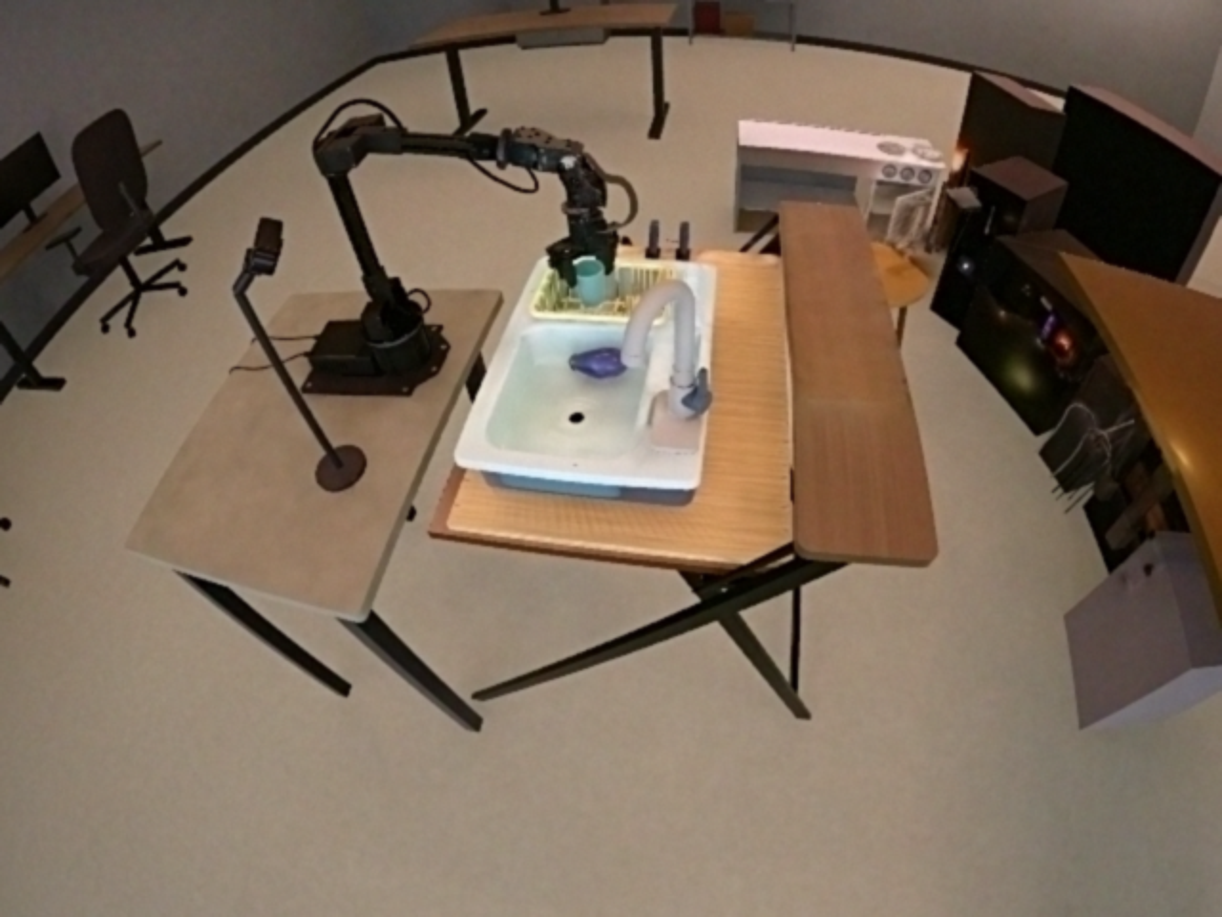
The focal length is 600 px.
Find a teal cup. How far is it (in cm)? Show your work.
Position in the image: (590, 281)
Edge pixels: (589, 259), (589, 307)
Size in pixels = 307 - 259 = 48 px
Physical size: about 6.4 cm
Distance = focal length * physical size / size in pixels = 600 * 6.4 / 48 = 80.0 cm
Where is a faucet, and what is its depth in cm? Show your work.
Position in the image: (686, 434)
Edge pixels: (653, 419), (700, 426)
Size in pixels = sqrt((700 - 653)^2 + (426 - 419)^2) = 48 px
Physical size: about 5.0 cm
Distance = focal length * physical size / size in pixels = 600 * 5.0 / 48 = 62.5 cm
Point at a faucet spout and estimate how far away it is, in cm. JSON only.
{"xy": [650, 306], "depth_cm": 46.8}
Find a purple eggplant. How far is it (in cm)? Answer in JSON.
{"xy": [611, 363], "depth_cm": 71.9}
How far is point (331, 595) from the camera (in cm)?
63.4
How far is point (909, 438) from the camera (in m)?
0.57
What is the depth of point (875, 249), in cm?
149.6
